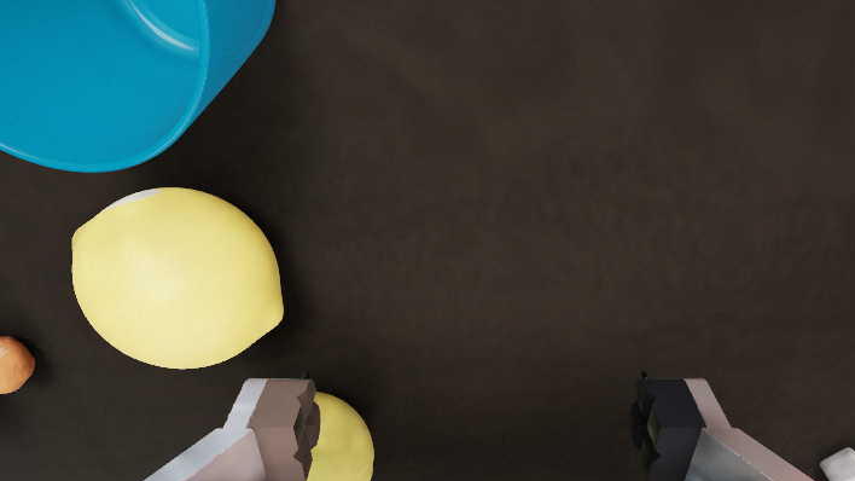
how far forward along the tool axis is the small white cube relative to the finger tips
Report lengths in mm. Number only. 92
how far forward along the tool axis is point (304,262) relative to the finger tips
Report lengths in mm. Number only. 118
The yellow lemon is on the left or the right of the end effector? left
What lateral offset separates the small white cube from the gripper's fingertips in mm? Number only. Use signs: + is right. 194
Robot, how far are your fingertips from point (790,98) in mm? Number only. 167
